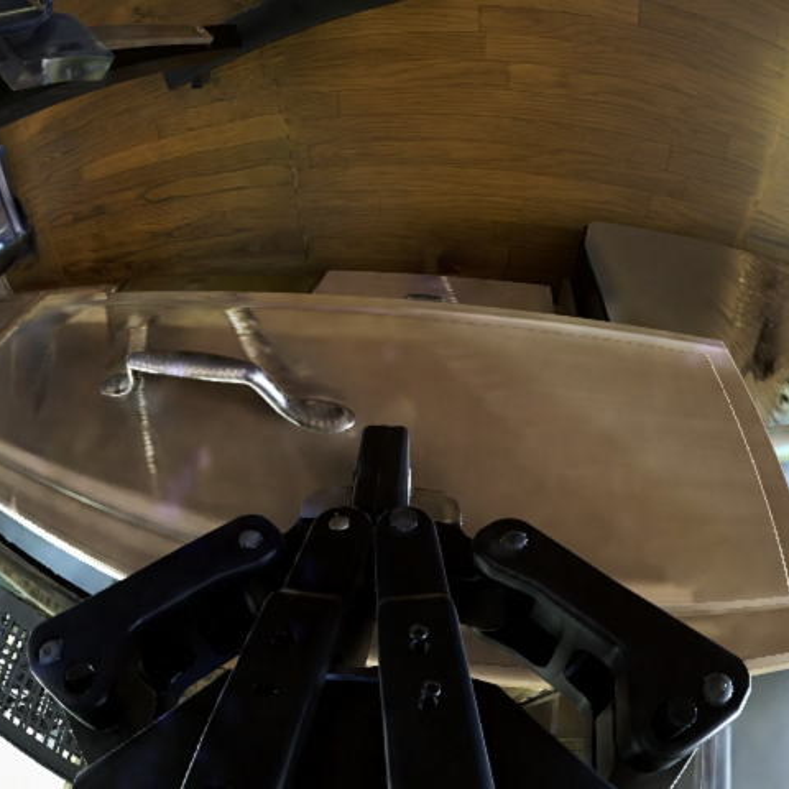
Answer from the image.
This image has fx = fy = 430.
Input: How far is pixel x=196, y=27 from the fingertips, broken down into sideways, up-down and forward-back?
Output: Left 13.7 centimeters / up 20.6 centimeters / forward 16.1 centimeters.
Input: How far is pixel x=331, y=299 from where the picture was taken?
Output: 21.1 centimeters.
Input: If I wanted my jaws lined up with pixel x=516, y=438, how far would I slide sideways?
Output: Right 4.2 centimeters.
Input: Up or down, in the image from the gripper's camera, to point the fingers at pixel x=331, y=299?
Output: Up.
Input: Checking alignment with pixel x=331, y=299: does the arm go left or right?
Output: Left.
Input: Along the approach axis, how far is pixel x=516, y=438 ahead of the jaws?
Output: 1.4 centimeters.
